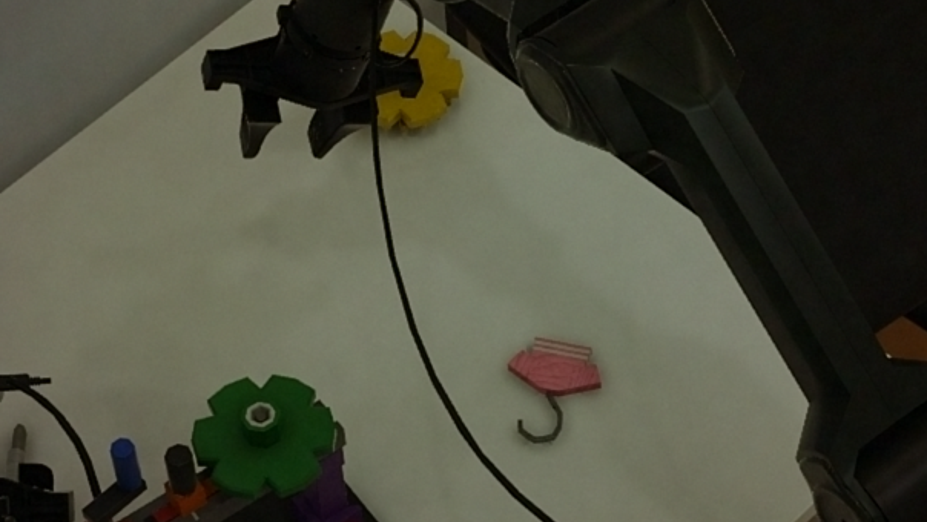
Give me the depth of the green gear. (Unit: feet) Answer in JSON.
=> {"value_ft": 6.1}
Do you know how wide the green gear is? (Unit: feet) Answer in JSON.
=> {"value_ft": 0.3}
